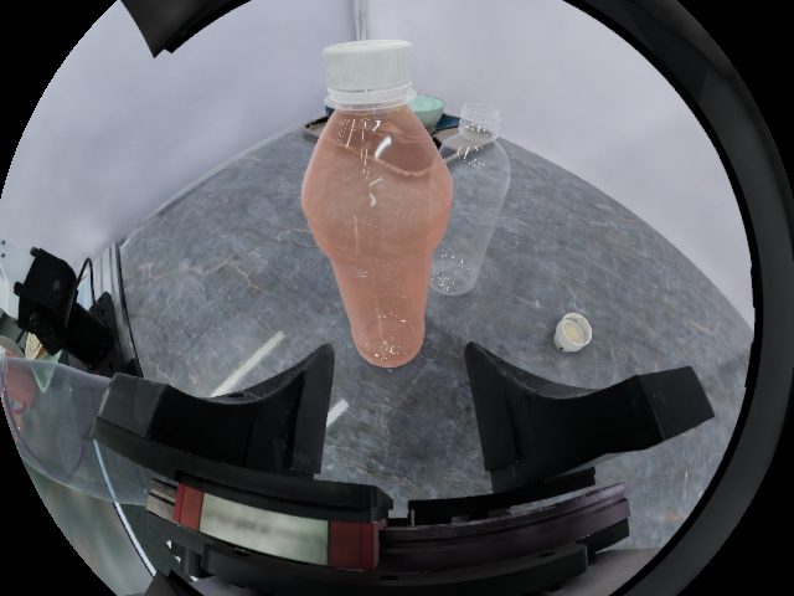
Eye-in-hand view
From the image, the width of the orange bottle located at 383,232 is estimated at 59 mm.
From the lens, the white bottle cap located at 396,58 is about 63 mm away.
